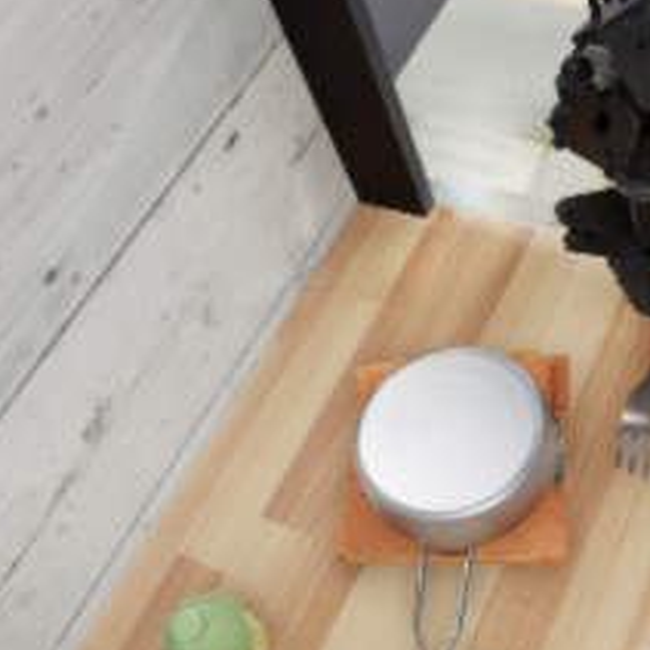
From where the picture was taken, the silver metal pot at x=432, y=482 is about 15.3 in away.
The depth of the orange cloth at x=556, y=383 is 17.0 in.
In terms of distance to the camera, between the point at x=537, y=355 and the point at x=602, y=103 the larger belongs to the point at x=537, y=355.
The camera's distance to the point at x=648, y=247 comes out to 14.1 in.
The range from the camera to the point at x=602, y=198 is 14.7 in.
